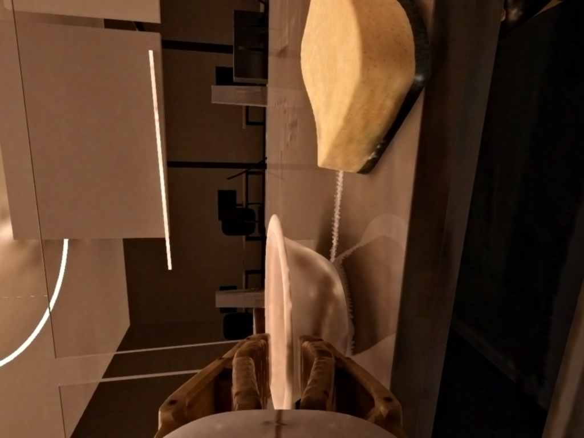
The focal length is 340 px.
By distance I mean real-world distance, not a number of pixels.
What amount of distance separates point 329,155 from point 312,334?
4.14 inches

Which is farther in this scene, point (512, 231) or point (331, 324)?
point (512, 231)

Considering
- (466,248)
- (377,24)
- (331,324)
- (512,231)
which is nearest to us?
(377,24)

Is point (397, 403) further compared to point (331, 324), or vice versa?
point (331, 324)

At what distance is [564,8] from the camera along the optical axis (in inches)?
12.51

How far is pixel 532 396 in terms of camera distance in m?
0.247

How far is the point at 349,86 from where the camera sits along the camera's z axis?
0.144 metres

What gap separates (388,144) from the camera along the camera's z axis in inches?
6.66

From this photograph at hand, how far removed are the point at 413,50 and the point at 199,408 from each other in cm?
16.0

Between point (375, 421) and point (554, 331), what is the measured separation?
28.6cm

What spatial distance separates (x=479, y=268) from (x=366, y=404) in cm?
36.5

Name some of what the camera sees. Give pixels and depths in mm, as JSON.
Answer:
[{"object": "sponge", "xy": [363, 112], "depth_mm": 152}]

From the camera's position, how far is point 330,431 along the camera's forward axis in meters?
0.071

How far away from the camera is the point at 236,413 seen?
83 mm

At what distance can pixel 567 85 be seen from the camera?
31.5cm

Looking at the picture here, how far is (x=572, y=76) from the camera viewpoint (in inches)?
12.21

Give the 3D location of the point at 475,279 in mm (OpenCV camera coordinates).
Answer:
(220, 73, 410)

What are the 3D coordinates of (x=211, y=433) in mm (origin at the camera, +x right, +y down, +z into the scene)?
(-17, 44, 71)
